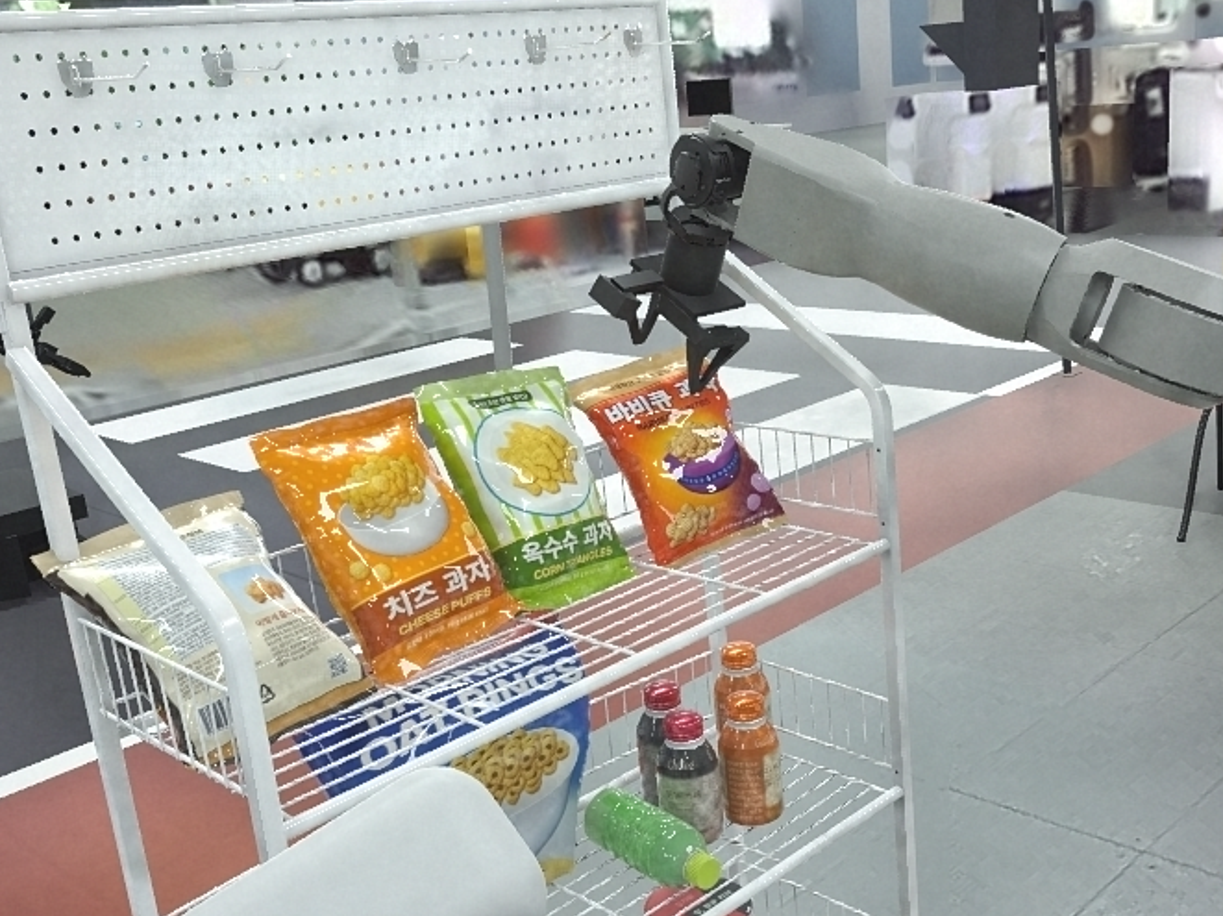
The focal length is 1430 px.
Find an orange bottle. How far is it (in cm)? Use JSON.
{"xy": [748, 763], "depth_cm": 139.6}
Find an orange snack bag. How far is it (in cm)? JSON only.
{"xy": [422, 546], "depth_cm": 121.0}
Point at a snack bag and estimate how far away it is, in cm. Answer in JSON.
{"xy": [668, 467], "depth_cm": 140.5}
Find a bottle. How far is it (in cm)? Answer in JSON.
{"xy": [698, 800], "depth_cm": 137.3}
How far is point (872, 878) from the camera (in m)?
2.476
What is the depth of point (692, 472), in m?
1.414
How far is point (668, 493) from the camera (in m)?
1.396
